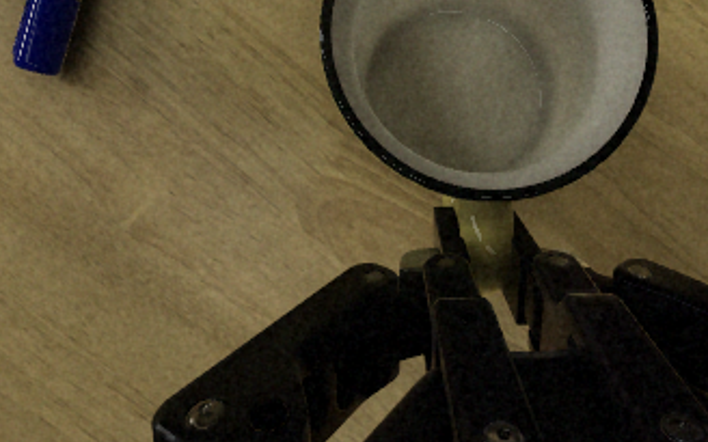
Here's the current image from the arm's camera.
Measured in 3D, the distance from the surface at (253,37) to the yellow mug @ (512,85) is 4.8 in.
From where the picture was taken, the yellow mug @ (512,85) is about 7.9 in away.
Measured point to point, the surface at (523,74) and the surface at (80,348) are 9.2 in apart.
The estimated distance from the surface at (441,324) to the surface at (458,371) is 0.5 in.
The distance from the camera to the surface at (80,348) is 10.1 in.
The camera sees the surface at (523,74) at a depth of 7.9 in.
